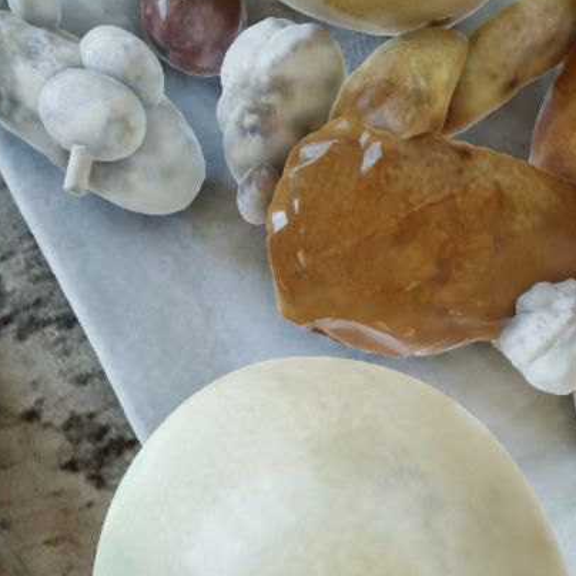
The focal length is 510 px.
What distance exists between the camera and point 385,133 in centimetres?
14.6

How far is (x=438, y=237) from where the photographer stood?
14.3cm

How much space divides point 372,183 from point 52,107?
9.2 centimetres

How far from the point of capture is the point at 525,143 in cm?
20.3

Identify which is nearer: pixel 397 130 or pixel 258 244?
pixel 397 130

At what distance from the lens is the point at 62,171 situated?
190mm

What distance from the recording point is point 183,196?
182 millimetres

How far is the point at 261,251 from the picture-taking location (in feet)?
0.655

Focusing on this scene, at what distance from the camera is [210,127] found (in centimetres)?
20.5

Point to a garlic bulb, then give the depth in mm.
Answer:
(543, 345), 146 mm

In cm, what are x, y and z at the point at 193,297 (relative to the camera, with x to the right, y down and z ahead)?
(-3.5, 0.4, 19.6)

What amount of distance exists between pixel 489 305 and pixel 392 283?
0.034 meters

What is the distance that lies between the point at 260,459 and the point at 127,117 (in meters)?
0.118

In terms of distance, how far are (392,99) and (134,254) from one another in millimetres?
103

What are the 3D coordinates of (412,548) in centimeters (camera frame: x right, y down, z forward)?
(1.5, 3.1, 5.7)

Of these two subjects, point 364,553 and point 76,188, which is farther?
point 76,188

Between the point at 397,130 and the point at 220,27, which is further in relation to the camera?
the point at 220,27

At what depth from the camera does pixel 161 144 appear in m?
0.168
